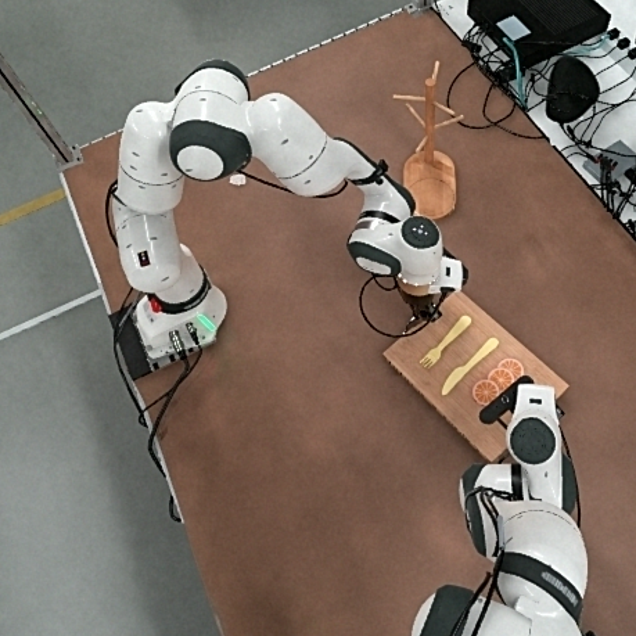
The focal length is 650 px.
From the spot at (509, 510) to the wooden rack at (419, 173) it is 1.03 meters.
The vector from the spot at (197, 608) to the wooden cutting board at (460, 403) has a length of 1.15 meters.
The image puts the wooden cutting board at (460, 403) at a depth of 1.37 meters.
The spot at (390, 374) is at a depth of 1.46 meters.
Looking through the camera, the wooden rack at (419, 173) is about 1.67 meters away.
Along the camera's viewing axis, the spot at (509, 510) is 0.85 meters out.
